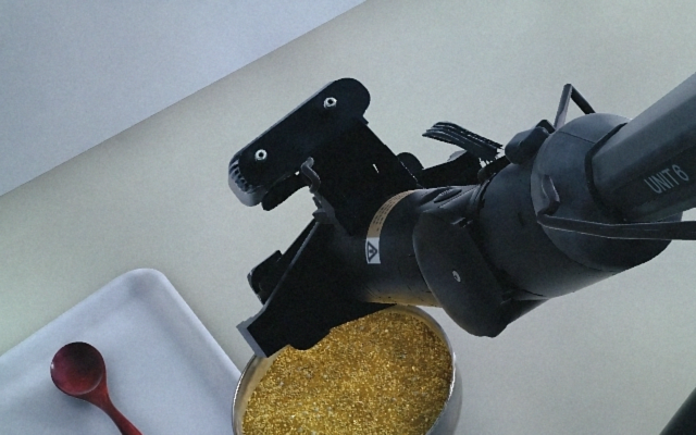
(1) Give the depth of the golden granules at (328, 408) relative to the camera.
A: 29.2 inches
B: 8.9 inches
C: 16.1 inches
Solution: A: 29.2 inches
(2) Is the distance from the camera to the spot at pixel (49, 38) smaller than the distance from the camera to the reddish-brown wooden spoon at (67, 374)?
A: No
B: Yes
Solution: A: No
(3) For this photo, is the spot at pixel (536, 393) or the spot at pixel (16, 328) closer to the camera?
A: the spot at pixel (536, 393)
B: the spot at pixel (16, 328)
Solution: A: the spot at pixel (536, 393)
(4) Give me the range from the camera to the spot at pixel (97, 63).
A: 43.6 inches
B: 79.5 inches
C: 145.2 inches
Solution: A: 43.6 inches
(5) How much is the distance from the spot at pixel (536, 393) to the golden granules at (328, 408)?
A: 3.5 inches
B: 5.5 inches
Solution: B: 5.5 inches
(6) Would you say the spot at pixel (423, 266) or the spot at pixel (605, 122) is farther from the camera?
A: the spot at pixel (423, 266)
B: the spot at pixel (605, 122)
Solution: A: the spot at pixel (423, 266)
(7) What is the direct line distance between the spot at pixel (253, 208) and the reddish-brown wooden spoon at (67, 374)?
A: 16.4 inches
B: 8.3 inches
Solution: B: 8.3 inches
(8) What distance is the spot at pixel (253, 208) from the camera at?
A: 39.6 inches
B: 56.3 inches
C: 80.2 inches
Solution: A: 39.6 inches
